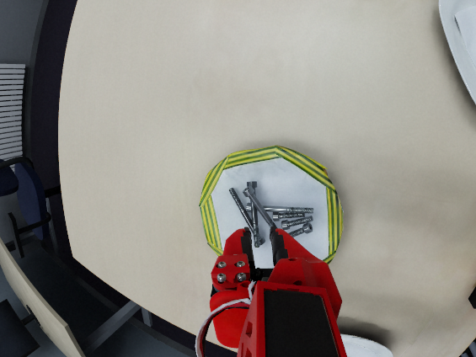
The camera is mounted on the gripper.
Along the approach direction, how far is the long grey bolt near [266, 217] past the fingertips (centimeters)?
2.8 cm
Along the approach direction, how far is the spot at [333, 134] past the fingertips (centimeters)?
3.7 cm
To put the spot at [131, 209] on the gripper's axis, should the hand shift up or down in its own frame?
down
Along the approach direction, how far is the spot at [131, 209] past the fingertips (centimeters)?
10.8 cm
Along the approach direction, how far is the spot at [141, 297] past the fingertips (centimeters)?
10.5 cm
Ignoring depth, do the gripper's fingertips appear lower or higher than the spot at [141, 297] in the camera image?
higher
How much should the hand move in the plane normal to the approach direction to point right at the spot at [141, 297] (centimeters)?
20.7 cm left, then 21.9 cm down
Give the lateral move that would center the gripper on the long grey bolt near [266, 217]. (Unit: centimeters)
1.4 cm right
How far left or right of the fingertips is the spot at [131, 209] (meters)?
0.177 m left
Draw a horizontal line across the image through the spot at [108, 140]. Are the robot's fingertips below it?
yes
